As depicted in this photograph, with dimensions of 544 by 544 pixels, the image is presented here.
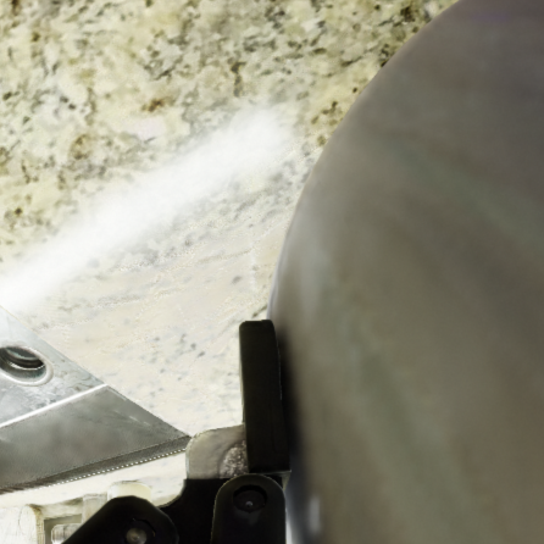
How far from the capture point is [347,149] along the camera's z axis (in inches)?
3.24

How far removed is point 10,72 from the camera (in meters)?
0.172

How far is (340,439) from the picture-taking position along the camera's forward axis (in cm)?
5.8

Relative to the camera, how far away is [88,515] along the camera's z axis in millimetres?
535

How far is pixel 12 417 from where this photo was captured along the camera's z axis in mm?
652

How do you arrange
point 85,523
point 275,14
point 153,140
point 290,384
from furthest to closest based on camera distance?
point 153,140 → point 275,14 → point 290,384 → point 85,523

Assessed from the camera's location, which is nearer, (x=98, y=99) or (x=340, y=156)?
(x=340, y=156)

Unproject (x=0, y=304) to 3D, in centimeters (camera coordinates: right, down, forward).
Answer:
(-20.4, 2.6, 27.6)

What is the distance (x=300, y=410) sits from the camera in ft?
0.248

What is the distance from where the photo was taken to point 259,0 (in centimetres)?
17.8

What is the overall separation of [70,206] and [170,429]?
36.9 centimetres

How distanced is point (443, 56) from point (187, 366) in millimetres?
337

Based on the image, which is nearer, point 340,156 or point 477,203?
point 477,203

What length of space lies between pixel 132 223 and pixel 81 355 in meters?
0.148

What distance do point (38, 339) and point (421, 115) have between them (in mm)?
596

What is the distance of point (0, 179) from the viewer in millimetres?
211

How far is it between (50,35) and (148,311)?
20.4 cm

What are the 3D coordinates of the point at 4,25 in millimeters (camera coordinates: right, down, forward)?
(-129, -122, 155)

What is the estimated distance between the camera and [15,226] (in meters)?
0.235

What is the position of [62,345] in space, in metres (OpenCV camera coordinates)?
(-0.171, 0.063, 0.318)

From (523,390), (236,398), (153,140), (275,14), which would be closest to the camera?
(523,390)

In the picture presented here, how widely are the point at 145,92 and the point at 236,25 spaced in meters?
0.058

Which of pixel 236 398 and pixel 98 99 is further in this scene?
pixel 236 398
